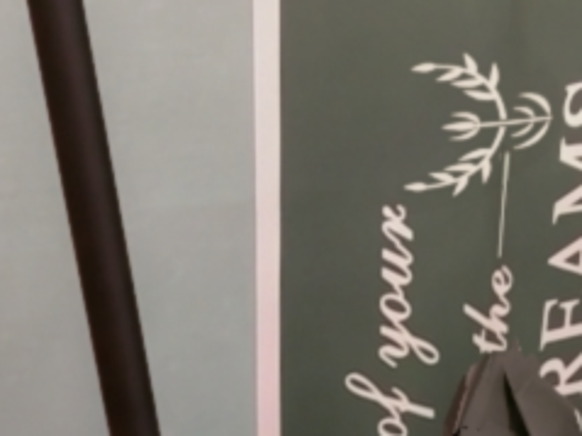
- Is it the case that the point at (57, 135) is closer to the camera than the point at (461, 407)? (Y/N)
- N
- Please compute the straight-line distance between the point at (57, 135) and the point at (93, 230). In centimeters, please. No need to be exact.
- 4 centimeters
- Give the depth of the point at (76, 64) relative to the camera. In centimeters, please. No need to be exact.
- 29 centimeters
